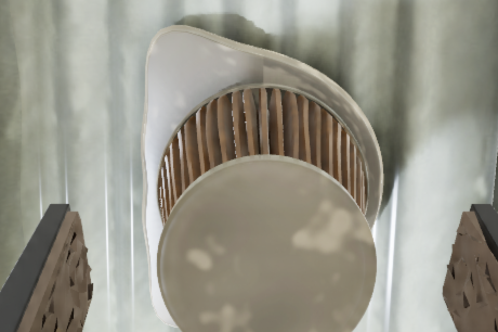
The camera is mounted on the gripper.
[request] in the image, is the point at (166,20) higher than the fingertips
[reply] Yes
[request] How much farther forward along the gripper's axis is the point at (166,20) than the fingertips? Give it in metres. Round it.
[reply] 0.10
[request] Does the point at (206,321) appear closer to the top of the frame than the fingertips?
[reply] No
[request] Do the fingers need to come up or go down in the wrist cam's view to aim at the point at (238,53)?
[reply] up
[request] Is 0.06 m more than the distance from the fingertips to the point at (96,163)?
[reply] No
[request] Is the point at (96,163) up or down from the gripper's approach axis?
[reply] down
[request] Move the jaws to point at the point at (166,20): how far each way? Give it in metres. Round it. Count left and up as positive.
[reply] [0.03, 0.02]
